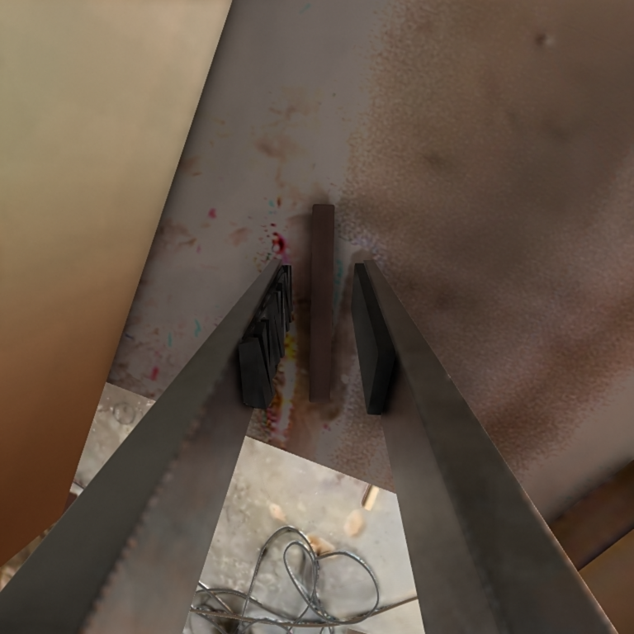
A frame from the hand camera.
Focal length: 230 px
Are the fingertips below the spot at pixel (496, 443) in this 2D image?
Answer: No.
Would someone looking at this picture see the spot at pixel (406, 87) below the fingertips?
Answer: No.
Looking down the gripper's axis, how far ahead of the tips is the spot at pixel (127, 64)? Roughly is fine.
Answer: 2 centimetres forward.
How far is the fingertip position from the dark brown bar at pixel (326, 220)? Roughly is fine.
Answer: Around 3 centimetres to the dark brown bar.
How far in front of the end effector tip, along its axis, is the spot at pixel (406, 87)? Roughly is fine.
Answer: Looks like 5 centimetres.
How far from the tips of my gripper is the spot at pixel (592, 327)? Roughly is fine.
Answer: I'd put it at 12 centimetres.
